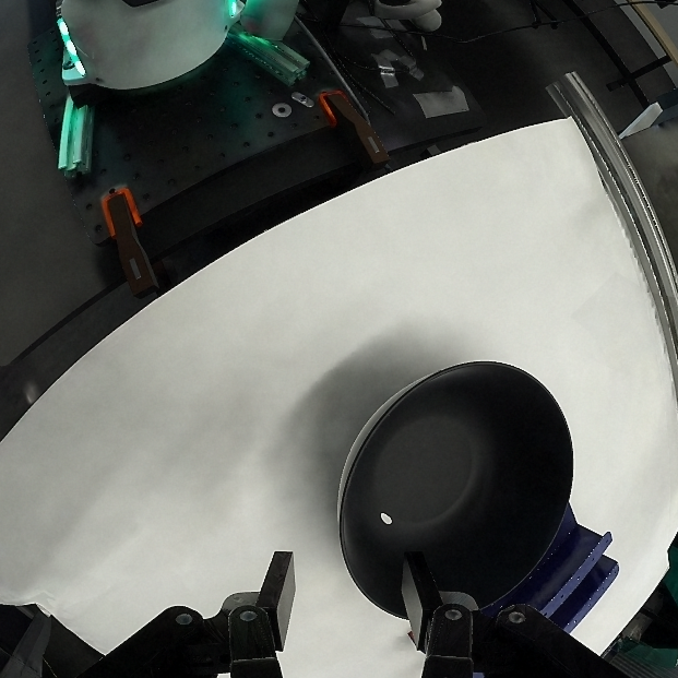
depth reading for the black bowl at (510, 480): 24.0 cm.
the white rounded gadget at (431, 19) depth value: 32.5 cm.
sensor-to-point at (147, 479) distance: 16.4 cm.
depth reading for the point at (389, 638): 22.7 cm.
camera-to-point at (154, 358) distance: 16.9 cm.
further back: the point at (183, 628) or the point at (419, 544): The point at (419, 544).
